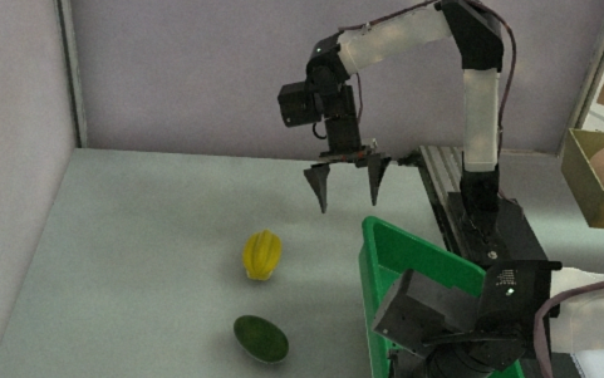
| distance the avocado seen at (256,342) to the yellow fruit seen at (263,251) | 18 centimeters |
| true distance pixel (270,377) to pixel (180,339) | 15 centimeters |
| the yellow fruit seen at (263,251) vs pixel (72,79) closest | The yellow fruit seen at (263,251) |
| sensor-to-avocado seen at (256,342) distance | 98 centimeters |
